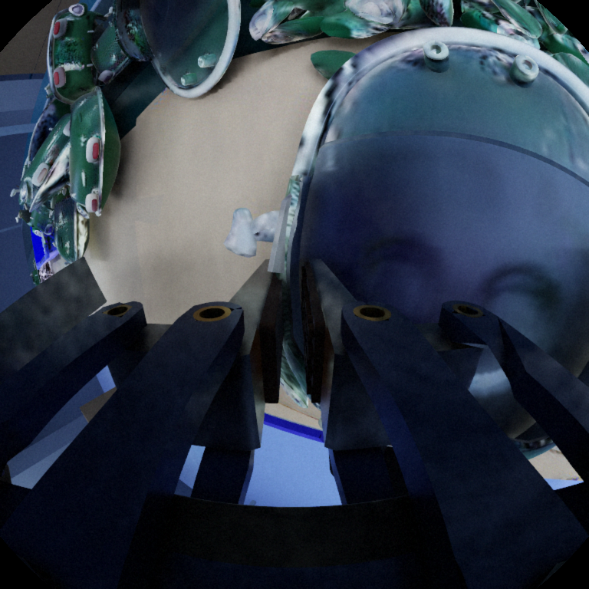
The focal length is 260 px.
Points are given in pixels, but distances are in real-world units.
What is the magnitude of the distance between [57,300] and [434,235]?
137 millimetres

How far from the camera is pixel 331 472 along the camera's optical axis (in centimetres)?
71.7

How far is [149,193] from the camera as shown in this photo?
218 mm

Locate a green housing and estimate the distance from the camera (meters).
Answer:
[100, 165], 0.175 meters

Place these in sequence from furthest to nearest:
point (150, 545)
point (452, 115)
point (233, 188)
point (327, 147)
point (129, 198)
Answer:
point (129, 198)
point (233, 188)
point (327, 147)
point (452, 115)
point (150, 545)

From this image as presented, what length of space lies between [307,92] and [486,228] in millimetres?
122

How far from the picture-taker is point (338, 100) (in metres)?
0.078

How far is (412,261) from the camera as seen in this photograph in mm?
87

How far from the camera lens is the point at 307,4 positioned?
0.075 metres

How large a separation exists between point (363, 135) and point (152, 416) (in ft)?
0.325

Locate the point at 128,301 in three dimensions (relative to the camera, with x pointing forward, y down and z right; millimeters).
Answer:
(308, 9, -226)

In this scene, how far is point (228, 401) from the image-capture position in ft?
0.127

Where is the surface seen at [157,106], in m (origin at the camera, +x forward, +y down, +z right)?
(0.180, -0.178, -0.130)

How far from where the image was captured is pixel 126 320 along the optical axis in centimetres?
3.5

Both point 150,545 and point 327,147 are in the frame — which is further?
point 327,147

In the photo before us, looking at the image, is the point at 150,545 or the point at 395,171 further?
the point at 395,171

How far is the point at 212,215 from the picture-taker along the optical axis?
0.600 feet

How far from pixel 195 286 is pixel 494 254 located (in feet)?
0.696
